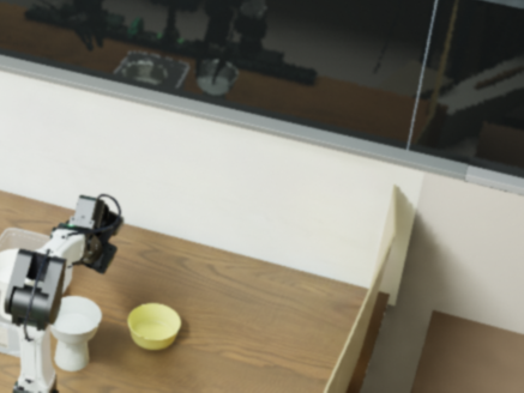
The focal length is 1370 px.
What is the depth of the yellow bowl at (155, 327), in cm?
312.4
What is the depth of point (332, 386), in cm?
257.9
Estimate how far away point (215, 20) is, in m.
3.053
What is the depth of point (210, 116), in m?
3.155
